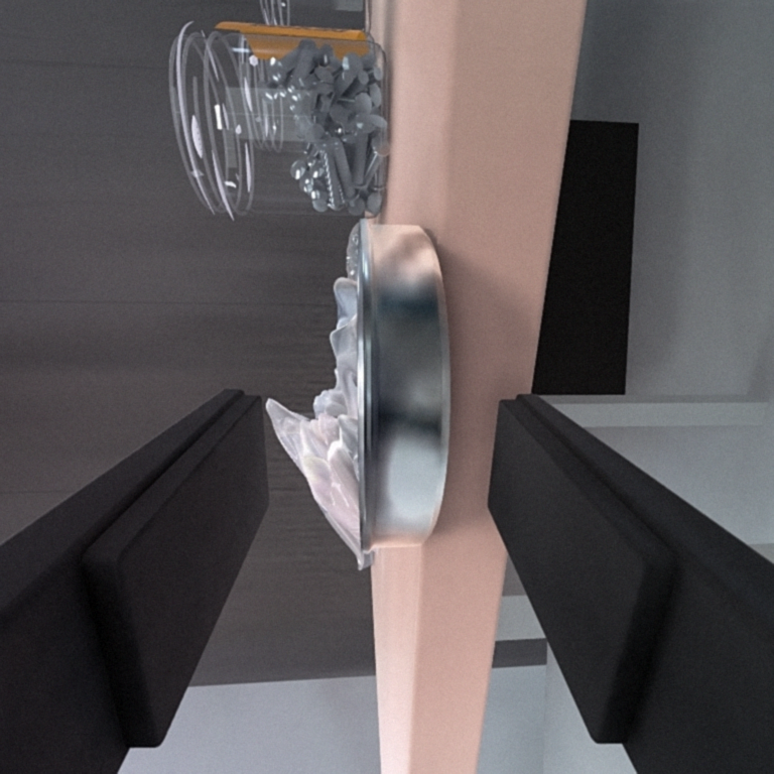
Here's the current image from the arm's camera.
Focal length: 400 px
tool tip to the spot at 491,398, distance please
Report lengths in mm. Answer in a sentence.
That's about 34 millimeters.
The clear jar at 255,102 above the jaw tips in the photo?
Yes.
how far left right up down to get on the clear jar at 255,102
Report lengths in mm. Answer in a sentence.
Shift it 54 millimeters left and 102 millimeters up.
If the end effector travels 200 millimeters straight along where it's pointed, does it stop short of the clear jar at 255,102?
no
